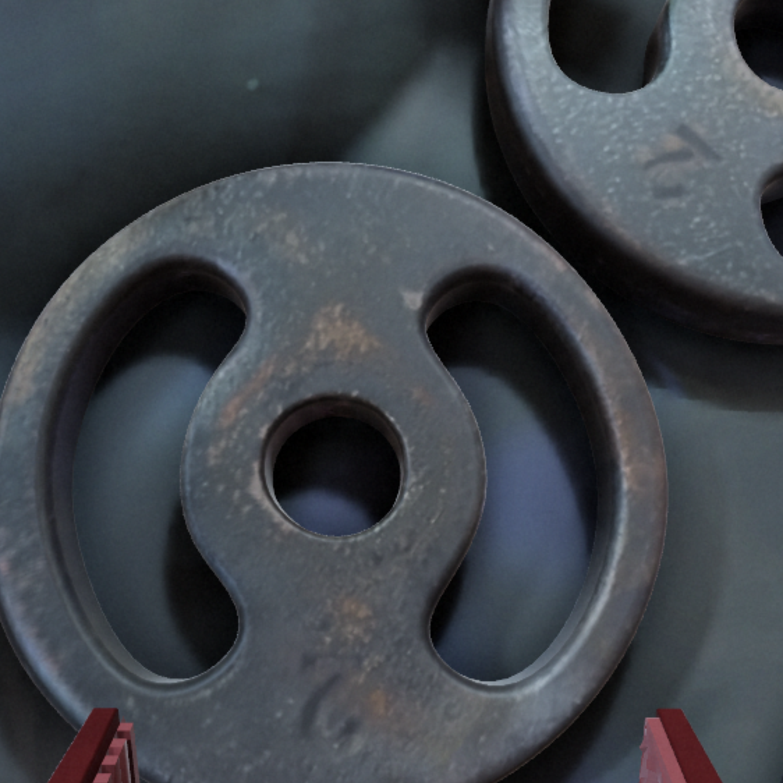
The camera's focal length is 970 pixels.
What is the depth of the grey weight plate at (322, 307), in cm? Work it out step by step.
Actual size ≈ 14.5 cm
Opposite edges: (54, 295), (596, 695)
Size in the image = √((596 − 54)² + (695 − 295)²) = 674 px
Distance from the camera = focal length × actual size / size in the image = 970 × 14.5 / 674 = 20.9 cm
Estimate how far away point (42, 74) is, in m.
0.248
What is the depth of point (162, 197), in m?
0.242
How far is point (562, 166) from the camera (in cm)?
22.3
